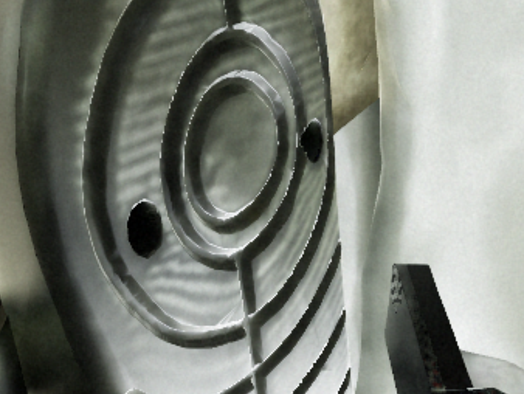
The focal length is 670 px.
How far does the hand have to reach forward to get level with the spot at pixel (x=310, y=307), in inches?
0.3 inches
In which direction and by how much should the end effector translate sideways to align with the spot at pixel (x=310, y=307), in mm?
Right by 23 millimetres
